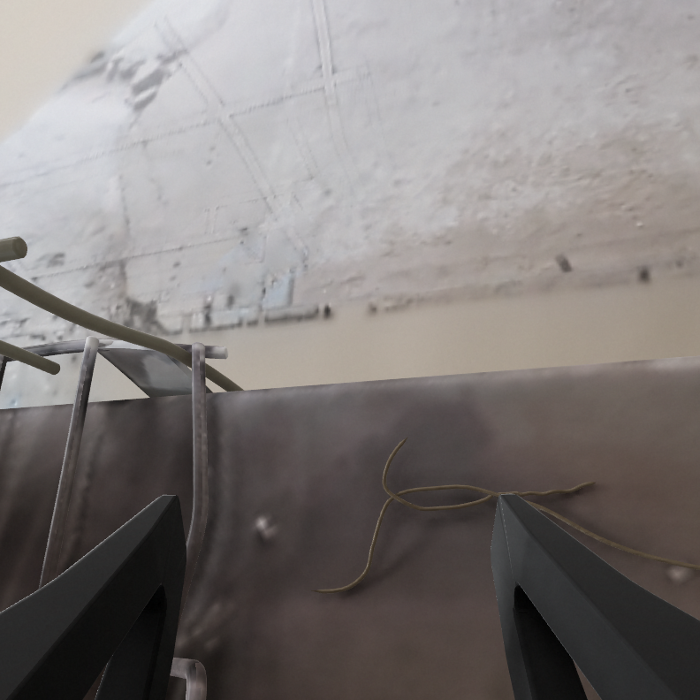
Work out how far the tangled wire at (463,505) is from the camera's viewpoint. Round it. 25cm
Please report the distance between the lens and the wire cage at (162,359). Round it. 30cm
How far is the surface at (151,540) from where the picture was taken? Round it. 10cm
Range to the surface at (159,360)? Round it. 31cm
